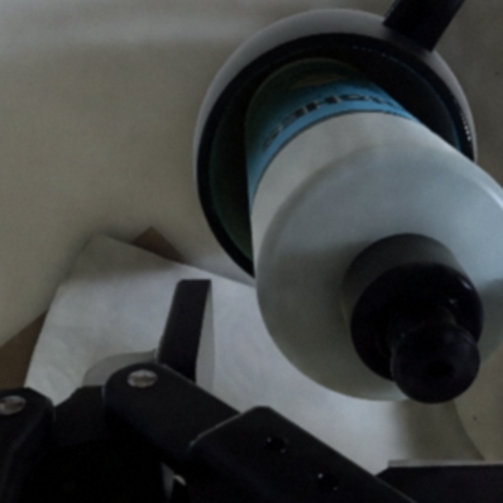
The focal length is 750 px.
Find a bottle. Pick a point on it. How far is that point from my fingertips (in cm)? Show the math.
Where the fingertips would meet: at (399, 291), depth ≈ 17.4 cm
Bottle: at (340, 168), depth ≈ 15.6 cm
Ahead = object depth - fingertip depth = 15.6 - 17.4 = -1.8 cm
Right of the fingertips ≈ -1.5 cm
Down from the fingertips ≈ -2.7 cm
Total distance = √(ahead² + right² + down²) = √((-1.8)² + (-1.5)² + (-2.7)²) = 3.6 cm
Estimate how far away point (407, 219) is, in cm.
15.6
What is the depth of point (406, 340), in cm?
13.0
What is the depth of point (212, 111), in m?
0.236
